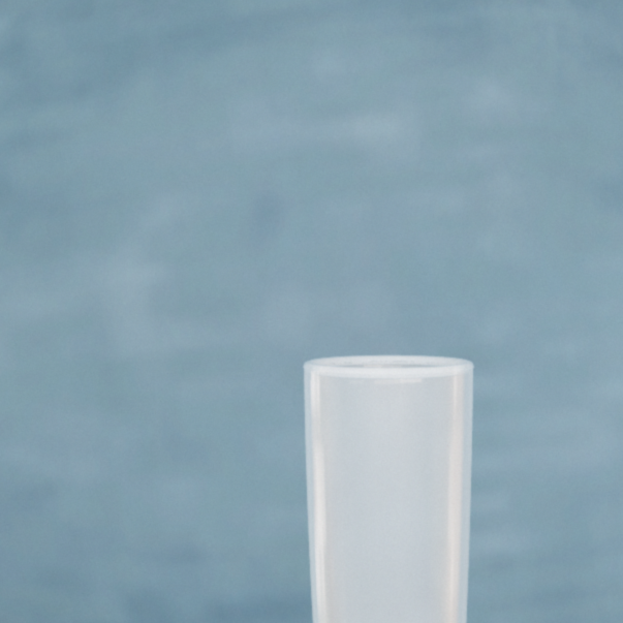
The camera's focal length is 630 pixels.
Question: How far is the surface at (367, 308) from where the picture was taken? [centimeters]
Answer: Around 8.9 centimeters

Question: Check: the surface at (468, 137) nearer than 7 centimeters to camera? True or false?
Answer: False

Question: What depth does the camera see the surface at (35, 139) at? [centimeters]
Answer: Around 9.7 centimeters

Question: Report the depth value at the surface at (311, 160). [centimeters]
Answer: Around 9.1 centimeters

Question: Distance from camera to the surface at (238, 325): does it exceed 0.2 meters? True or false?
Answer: False

